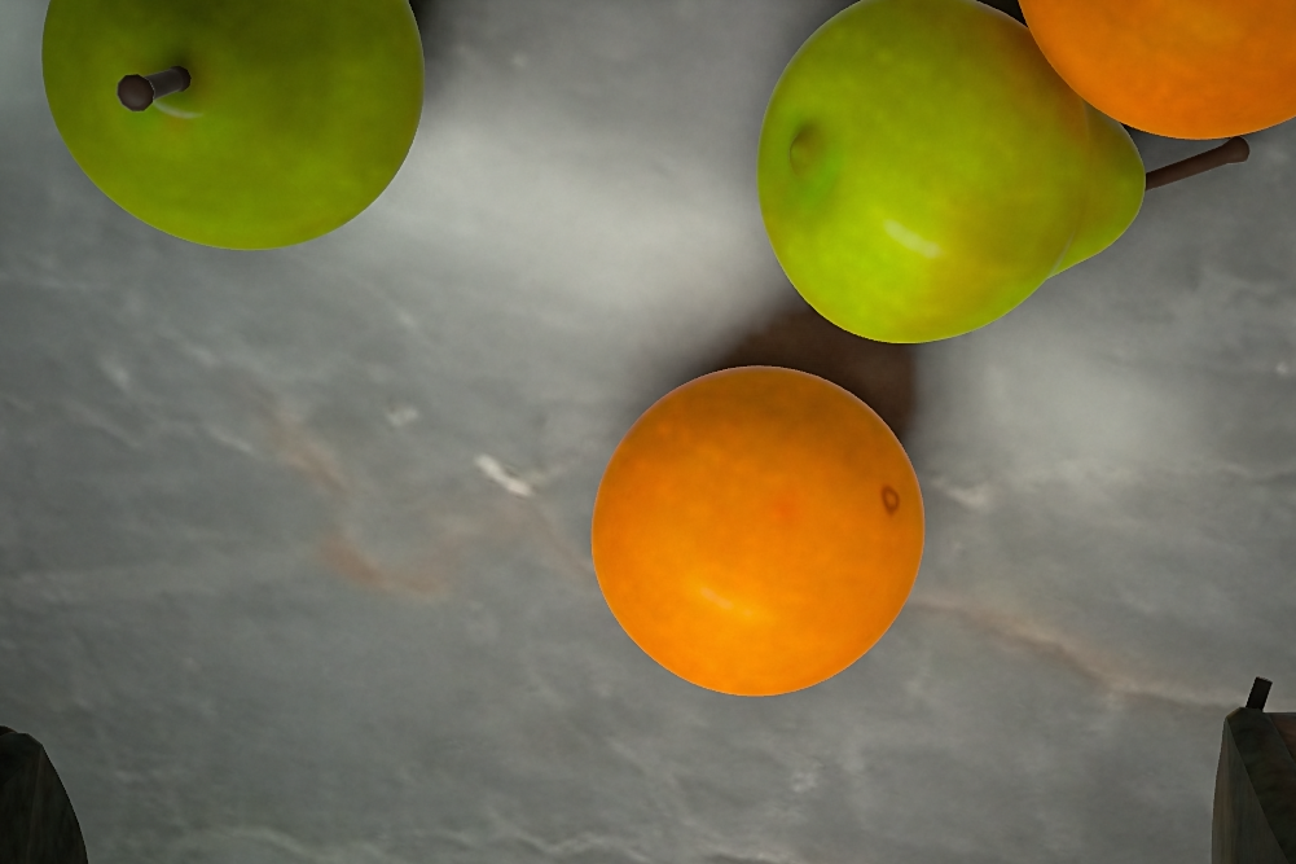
The width of the orange fake fruit at (x=719, y=538) is 0.03m.
